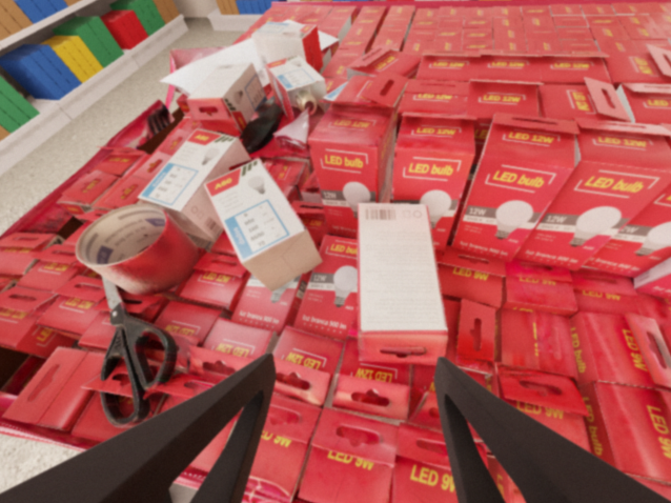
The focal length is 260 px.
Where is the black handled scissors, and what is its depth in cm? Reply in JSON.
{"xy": [129, 340], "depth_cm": 22.0}
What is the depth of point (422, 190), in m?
0.22
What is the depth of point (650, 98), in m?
0.21
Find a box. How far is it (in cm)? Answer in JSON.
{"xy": [409, 316], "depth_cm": 16.9}
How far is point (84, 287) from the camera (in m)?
0.27
